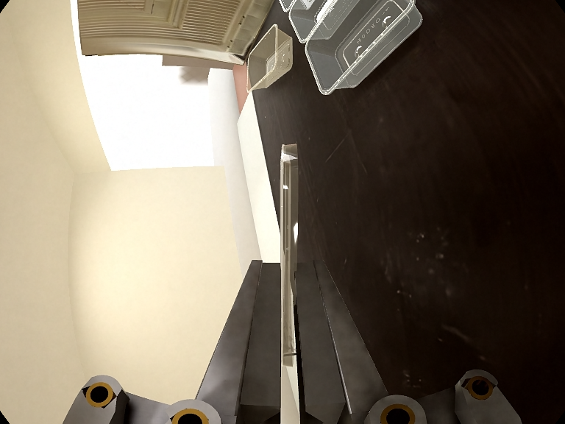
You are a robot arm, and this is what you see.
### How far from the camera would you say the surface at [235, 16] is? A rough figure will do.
0.48 metres

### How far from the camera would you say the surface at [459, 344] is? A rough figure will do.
0.16 metres

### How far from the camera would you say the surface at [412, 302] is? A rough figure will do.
0.22 metres

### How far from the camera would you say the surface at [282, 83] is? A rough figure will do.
0.45 metres

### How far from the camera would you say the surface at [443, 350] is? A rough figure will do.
0.18 metres

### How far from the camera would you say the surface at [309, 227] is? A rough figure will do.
0.41 metres

